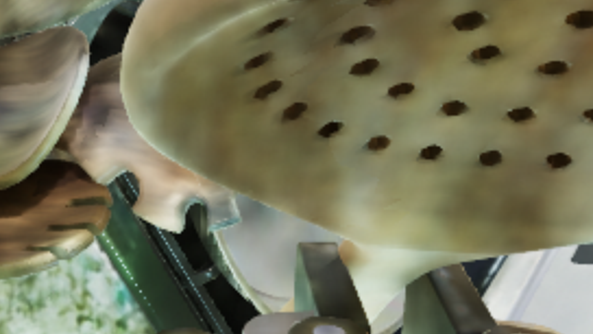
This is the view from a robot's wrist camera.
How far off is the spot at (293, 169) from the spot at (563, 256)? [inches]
About 23.7 in
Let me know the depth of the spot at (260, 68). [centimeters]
About 8.1 cm
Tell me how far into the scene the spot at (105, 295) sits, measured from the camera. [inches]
About 22.2 in
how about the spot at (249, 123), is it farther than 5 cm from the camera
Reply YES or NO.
YES
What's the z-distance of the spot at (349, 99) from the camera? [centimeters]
About 9.3 cm
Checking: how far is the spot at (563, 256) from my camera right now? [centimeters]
About 67.0 cm
